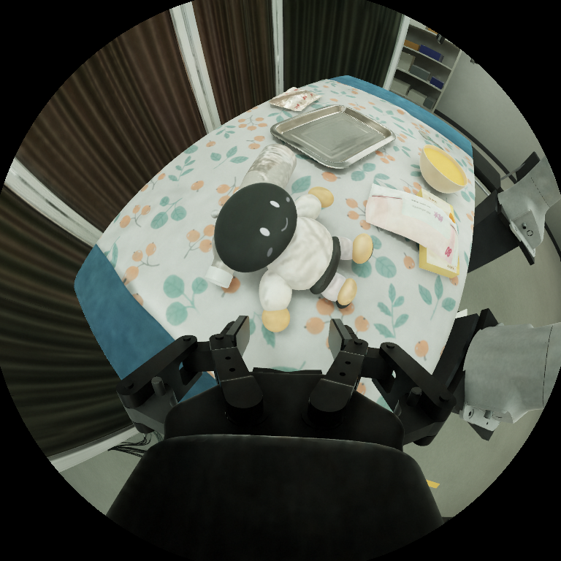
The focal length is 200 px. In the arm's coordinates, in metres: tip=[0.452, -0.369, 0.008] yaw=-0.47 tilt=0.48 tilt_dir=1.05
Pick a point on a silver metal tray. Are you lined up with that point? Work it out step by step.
Silver metal tray: at (355, 134)
Spot straight below the gripper: (287, 333)
Gap right in the image ~ 0.136 m
Gap up in the image ~ 0.402 m
Image right, in the arm's axes = (cos(yaw), sin(yaw)) = (cos(-0.47), sin(-0.47)) = (0.892, -0.453)
Image up, in the arm's axes = (-sin(yaw), cos(yaw)) = (0.453, 0.892)
Move = gap right * image right + gap up * image up = 0.136 * (0.892, -0.453) + 0.402 * (0.453, 0.892) = (0.303, 0.297) m
Goal = tip + move = (0.452, -0.369) + (0.303, 0.297) = (0.755, -0.072) m
Length of the move = sqrt(0.303**2 + 0.297**2) = 0.424 m
Lined up (within 0.02 m)? 0.424 >= 0.02, so no
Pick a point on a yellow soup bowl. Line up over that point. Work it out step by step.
Yellow soup bowl: at (443, 172)
Spot straight below the gripper: (287, 333)
Gap right in the image ~ 0.291 m
Gap up in the image ~ 0.281 m
Image right, in the arm's axes = (cos(yaw), sin(yaw)) = (cos(-0.47), sin(-0.47)) = (0.892, -0.453)
Image up, in the arm's axes = (-sin(yaw), cos(yaw)) = (0.453, 0.892)
Move = gap right * image right + gap up * image up = 0.291 * (0.892, -0.453) + 0.281 * (0.453, 0.892) = (0.387, 0.119) m
Goal = tip + move = (0.452, -0.369) + (0.387, 0.119) = (0.839, -0.250) m
Length of the move = sqrt(0.387**2 + 0.119**2) = 0.405 m
Lined up to begin with (within 0.02 m)? 0.405 >= 0.02, so no
